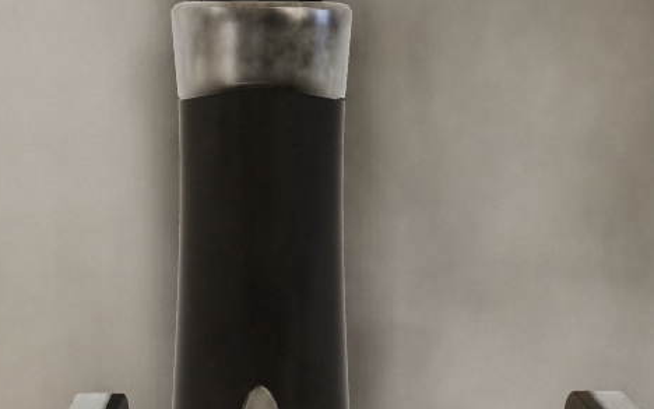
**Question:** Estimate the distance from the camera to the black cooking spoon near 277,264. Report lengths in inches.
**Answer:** 5.7 inches

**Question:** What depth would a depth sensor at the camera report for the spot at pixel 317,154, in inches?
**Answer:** 5.6 inches

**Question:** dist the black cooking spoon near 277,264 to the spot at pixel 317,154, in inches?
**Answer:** 0.6 inches

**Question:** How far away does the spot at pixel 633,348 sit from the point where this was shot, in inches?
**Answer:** 7.1 inches

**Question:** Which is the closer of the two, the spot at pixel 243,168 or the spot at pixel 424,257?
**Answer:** the spot at pixel 243,168

